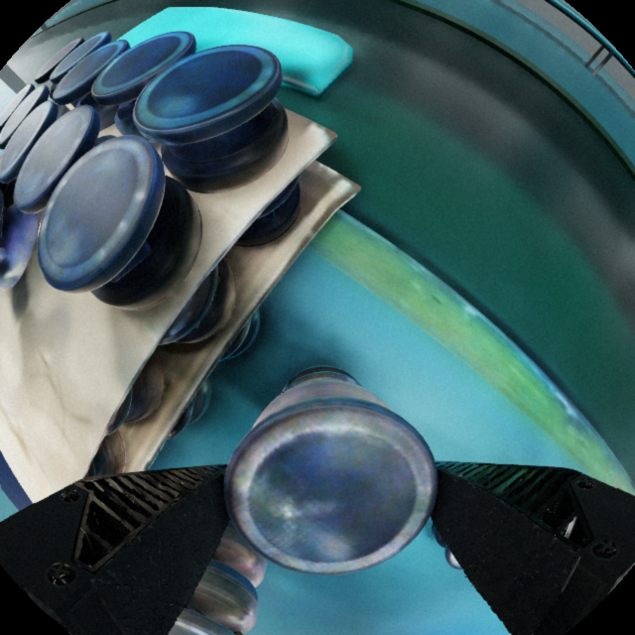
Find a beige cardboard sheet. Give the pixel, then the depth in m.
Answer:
[190,376], 0.146 m

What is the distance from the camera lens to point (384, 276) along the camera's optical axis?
7.99 inches

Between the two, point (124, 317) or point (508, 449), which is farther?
point (508, 449)

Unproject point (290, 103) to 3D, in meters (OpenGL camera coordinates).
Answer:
(-0.029, 0.230, -0.236)

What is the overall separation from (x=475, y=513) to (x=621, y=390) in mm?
411

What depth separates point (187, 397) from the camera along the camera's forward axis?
144mm

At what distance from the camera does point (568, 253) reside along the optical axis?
8.65 inches

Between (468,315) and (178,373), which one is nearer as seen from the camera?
(178,373)

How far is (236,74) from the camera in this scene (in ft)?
0.235

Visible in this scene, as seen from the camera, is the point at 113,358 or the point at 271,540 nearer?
the point at 271,540

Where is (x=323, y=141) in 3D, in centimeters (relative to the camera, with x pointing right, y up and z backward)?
(0.3, 8.4, -11.4)

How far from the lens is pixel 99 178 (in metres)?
0.067

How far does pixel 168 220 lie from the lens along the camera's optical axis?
9.1 cm

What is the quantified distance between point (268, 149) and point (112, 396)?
12.9 centimetres

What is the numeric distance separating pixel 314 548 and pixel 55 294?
0.565ft

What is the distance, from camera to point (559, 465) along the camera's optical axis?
182 mm

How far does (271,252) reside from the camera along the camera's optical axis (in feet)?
0.504

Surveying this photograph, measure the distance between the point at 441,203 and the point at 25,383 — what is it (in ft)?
1.152
